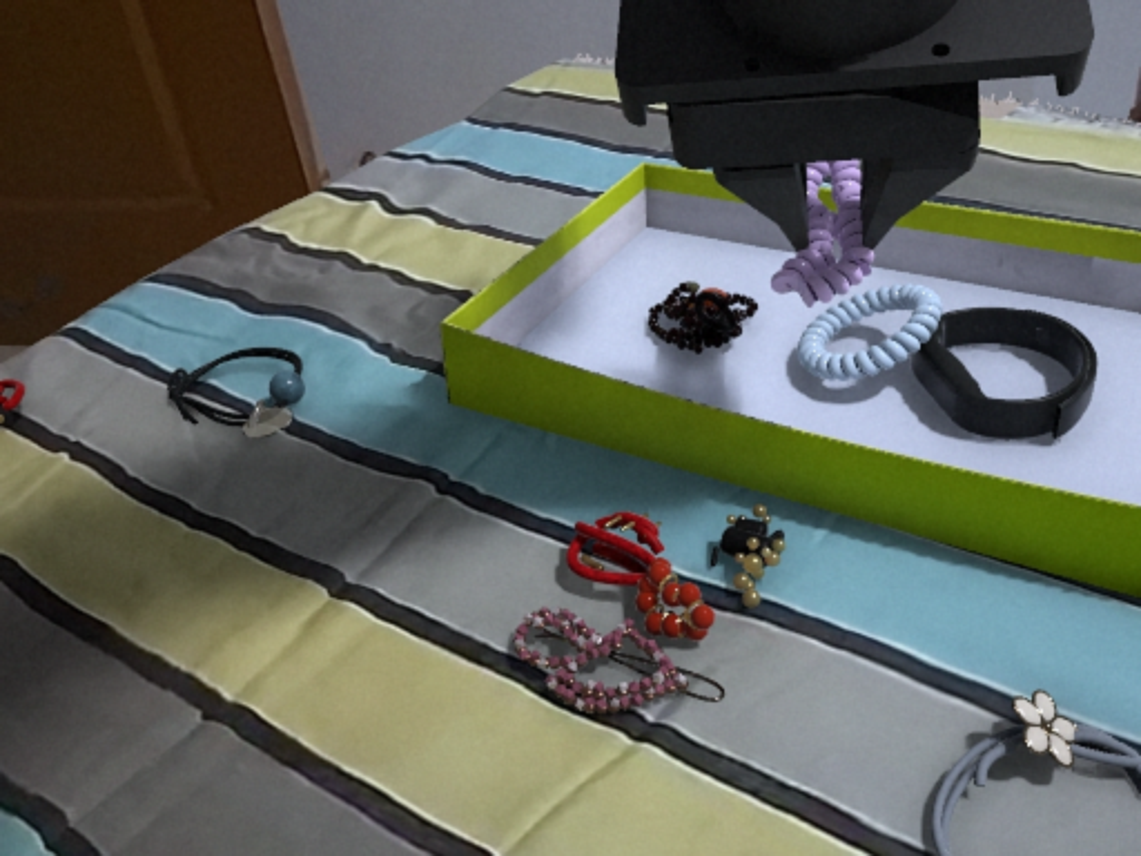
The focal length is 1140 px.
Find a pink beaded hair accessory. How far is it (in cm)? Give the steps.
Position in the image: (593, 692)
Opposite edges: (515, 649), (721, 686)
Size in the image = sqrt((721 - 515)^2 + (686 - 649)^2) = 209 px
Real size: about 5.8 cm
Depth = focal length * real size / size in the image = 1140 * 5.8 / 209 = 31.6 cm
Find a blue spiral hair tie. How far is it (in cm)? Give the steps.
Position in the image: (810, 360)
Opposite edges: (802, 366), (940, 297)
Size in the image = sqrt((940 - 802)^2 + (366 - 297)^2) = 154 px
Real size: about 5.2 cm
Depth = focal length * real size / size in the image = 1140 * 5.2 / 154 = 38.5 cm
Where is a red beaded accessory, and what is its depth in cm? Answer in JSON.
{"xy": [647, 587], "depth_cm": 32.4}
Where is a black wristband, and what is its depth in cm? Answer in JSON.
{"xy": [948, 380], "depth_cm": 37.6}
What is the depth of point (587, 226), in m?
0.477
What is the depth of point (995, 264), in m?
0.443
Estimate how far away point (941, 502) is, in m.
0.327
